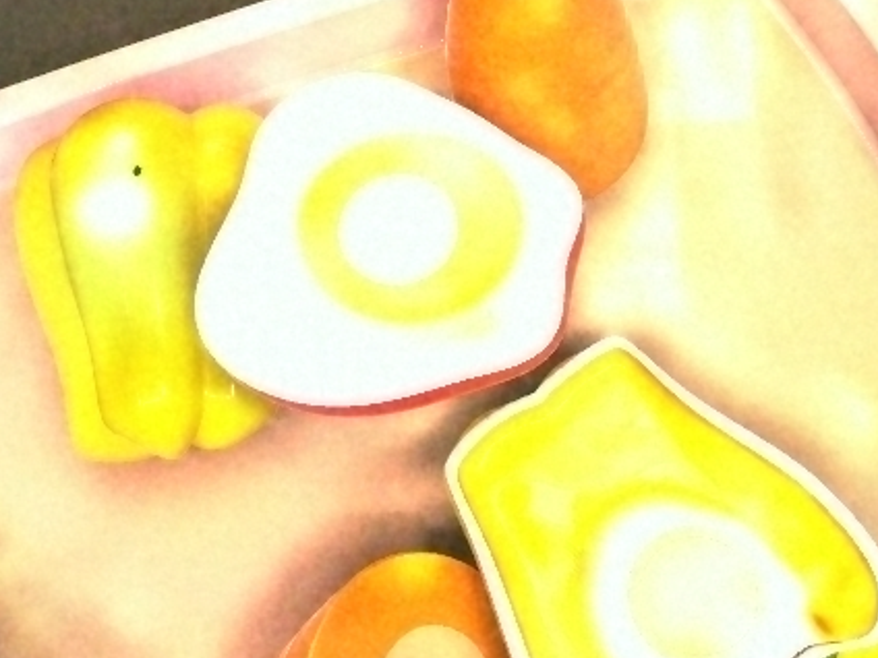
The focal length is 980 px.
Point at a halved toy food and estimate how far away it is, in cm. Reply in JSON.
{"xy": [386, 210], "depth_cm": 14.1}
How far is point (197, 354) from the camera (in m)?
0.148
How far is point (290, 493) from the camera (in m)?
0.155
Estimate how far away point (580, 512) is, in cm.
13.2
